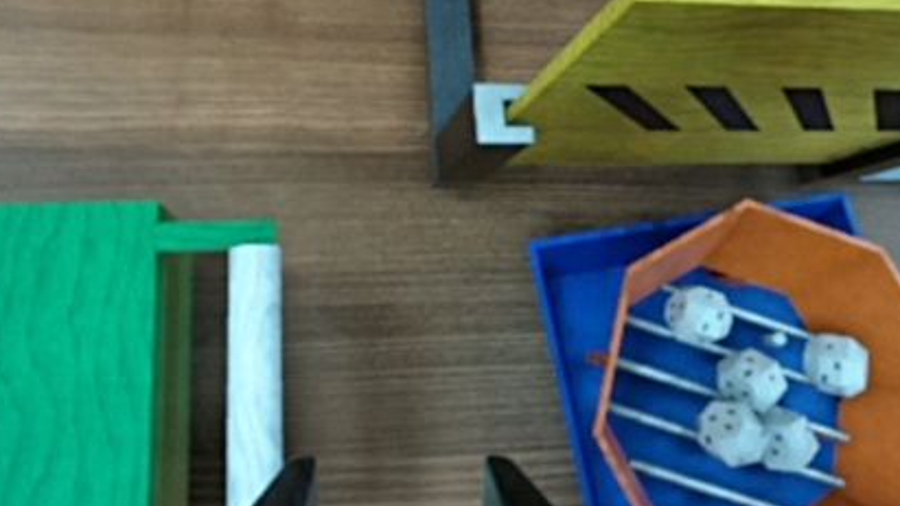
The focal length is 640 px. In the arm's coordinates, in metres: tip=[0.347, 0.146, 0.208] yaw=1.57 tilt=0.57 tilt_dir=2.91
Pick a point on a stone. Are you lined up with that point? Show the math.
Stone: pixel (798, 439)
Going straight down, the gripper lands at: (329, 390)
Error right in the picture ≈ 0.169 m
Error up in the picture ≈ -0.014 m
Picture right, in the arm's axes = (cos(yaw), sin(yaw)) = (cos(1.57), sin(1.57)) = (0.001, 1.000)
Picture up, in the arm's axes = (-sin(yaw), cos(yaw)) = (-1.000, 0.001)
Move = error right · picture right + error up · picture up = 0.169 · (0.001, 1.000) + (-0.014) · (-1.000, 0.001) = (0.014, 0.169) m
Goal = tip + move = (0.347, 0.146) + (0.014, 0.169) = (0.361, 0.315) m
Length of the move = √(0.014² + 0.169²) = 0.170 m
Lined up (within 0.02 m)? 0.170 ≥ 0.02, so no
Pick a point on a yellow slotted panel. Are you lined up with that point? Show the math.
Yellow slotted panel: pixel (828, 71)
Going straight down, the gripper lands at: (329, 390)
Error right in the picture ≈ 0.131 m
Error up in the picture ≈ 0.096 m
Picture right, in the arm's axes = (cos(yaw), sin(yaw)) = (cos(1.57), sin(1.57)) = (0.001, 1.000)
Picture up, in the arm's axes = (-sin(yaw), cos(yaw)) = (-1.000, 0.001)
Move = error right · picture right + error up · picture up = 0.131 · (0.001, 1.000) + 0.096 · (-1.000, 0.001) = (-0.096, 0.131) m
Goal = tip + move = (0.347, 0.146) + (-0.096, 0.131) = (0.251, 0.277) m
Length of the move = √((-0.096)² + 0.131²) = 0.162 m
Lined up (within 0.02 m)? 0.162 ≥ 0.02, so no
